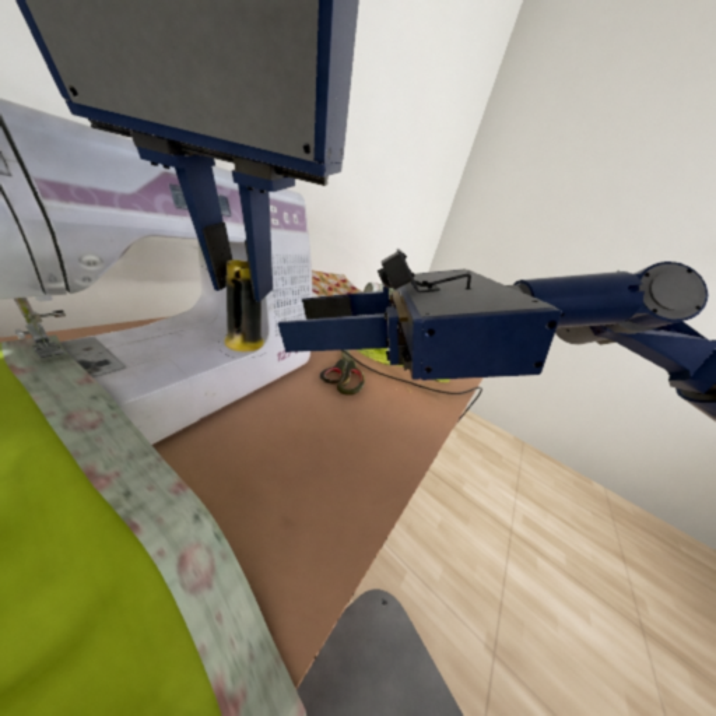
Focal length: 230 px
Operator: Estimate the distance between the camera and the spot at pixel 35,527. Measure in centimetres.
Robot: 15.9cm
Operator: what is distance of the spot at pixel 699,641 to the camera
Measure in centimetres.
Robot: 84.4cm
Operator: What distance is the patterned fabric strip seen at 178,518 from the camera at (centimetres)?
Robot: 16.4cm
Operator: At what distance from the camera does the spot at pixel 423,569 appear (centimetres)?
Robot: 85.4cm
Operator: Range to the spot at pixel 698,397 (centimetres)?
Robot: 21.6cm
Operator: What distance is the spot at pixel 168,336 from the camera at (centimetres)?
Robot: 31.6cm
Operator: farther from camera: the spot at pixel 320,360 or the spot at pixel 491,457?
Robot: the spot at pixel 491,457
